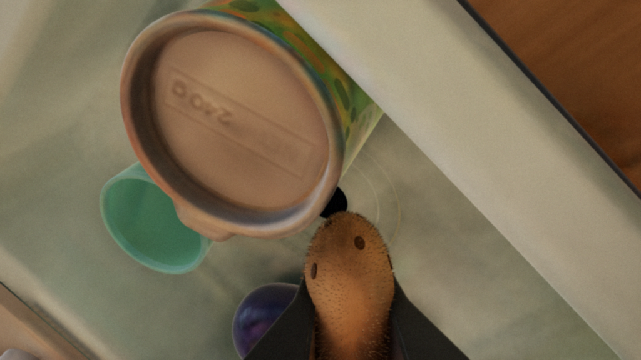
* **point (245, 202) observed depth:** 17.9 cm
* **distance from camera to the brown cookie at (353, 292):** 17.5 cm
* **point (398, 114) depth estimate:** 14.2 cm
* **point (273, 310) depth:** 24.4 cm
